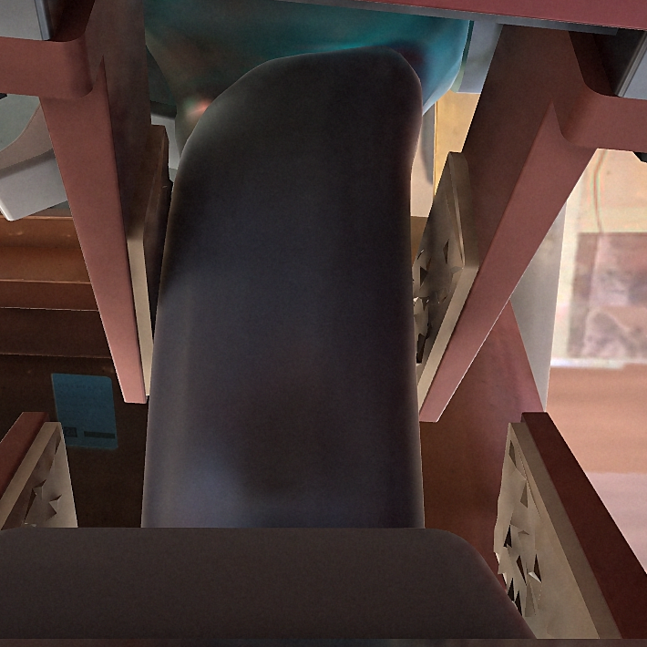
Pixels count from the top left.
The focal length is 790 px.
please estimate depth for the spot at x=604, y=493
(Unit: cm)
It's 130.5 centimetres away.
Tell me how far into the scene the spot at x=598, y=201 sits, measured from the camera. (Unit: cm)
That's 109.9 centimetres.
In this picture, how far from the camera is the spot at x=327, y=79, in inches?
Roughly 4.6 inches from the viewpoint.
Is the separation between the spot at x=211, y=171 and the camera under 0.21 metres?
yes
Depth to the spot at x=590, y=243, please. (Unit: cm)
It's about 112.5 centimetres away.
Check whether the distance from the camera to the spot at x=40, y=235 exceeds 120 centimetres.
no
